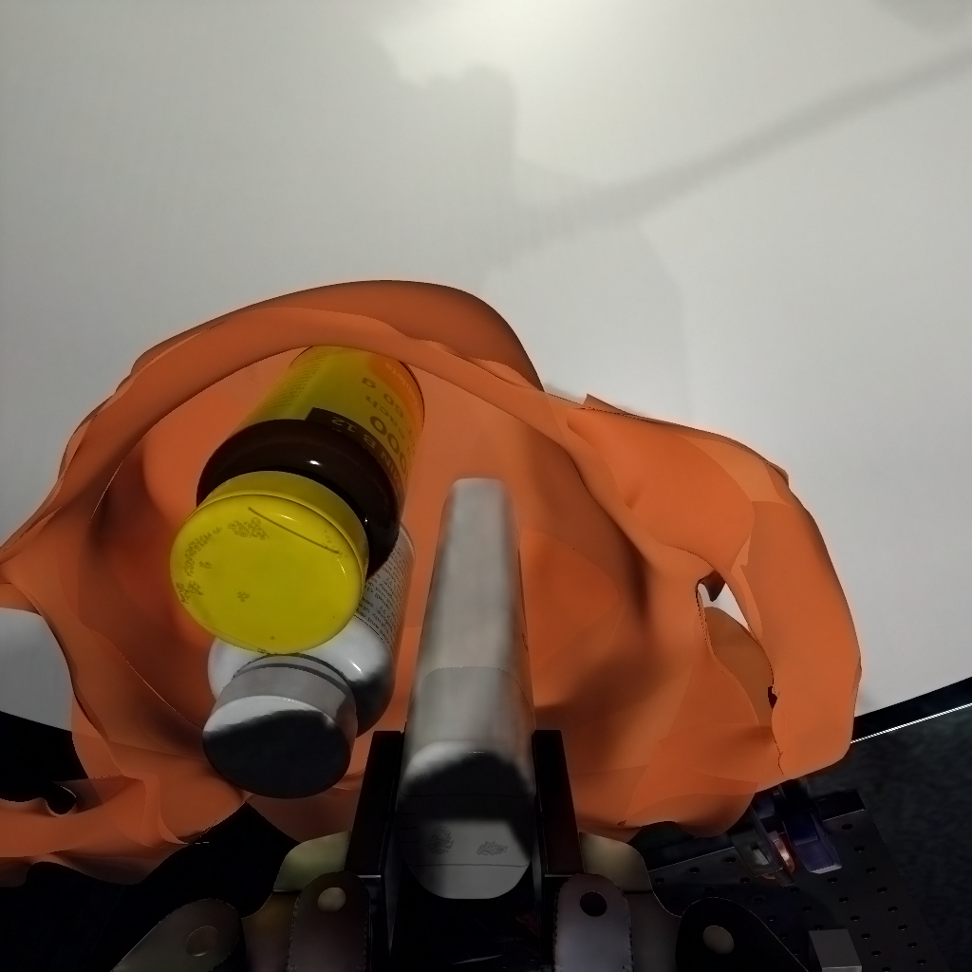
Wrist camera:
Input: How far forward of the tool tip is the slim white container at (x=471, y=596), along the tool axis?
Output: around 25 mm
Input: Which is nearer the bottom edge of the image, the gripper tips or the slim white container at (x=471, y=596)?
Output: the gripper tips
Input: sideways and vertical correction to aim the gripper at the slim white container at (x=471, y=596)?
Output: right 0 mm / up 30 mm
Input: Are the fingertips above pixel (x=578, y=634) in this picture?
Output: no
